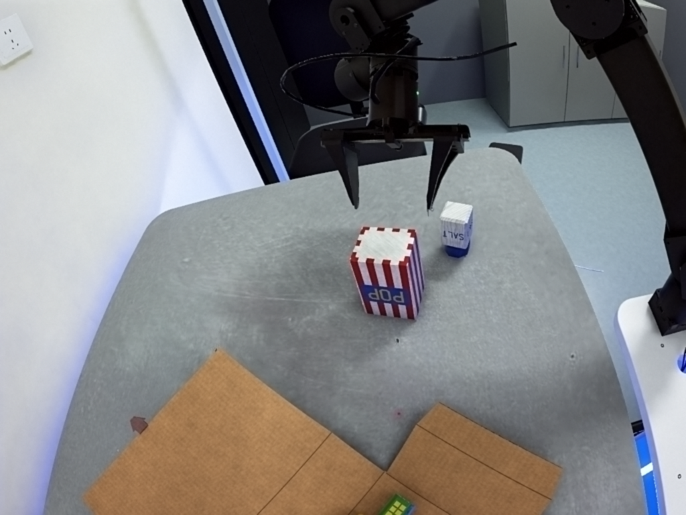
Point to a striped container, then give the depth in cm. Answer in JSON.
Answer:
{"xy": [386, 271], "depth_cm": 36.2}

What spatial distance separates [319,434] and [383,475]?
77 millimetres

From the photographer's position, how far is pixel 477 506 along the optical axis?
249mm

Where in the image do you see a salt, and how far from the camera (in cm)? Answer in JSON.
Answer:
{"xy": [459, 216], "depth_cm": 41.5}

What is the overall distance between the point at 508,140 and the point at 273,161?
4.923ft

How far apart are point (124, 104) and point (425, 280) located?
2.520ft

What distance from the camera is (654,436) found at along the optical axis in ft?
0.769

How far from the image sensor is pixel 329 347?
42.1cm

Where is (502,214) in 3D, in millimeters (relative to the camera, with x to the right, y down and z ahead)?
(241, -65, 493)

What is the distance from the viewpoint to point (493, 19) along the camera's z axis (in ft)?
5.192

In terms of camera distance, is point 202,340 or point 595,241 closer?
point 202,340

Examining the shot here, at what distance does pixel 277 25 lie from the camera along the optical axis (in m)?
1.195

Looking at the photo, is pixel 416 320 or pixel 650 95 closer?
pixel 650 95

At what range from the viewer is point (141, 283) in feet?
1.961

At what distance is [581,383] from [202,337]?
0.492 meters

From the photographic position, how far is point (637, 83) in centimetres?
18.3

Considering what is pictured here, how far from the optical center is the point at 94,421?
0.412m

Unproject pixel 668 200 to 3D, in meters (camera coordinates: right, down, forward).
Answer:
(0.294, -0.052, 0.221)
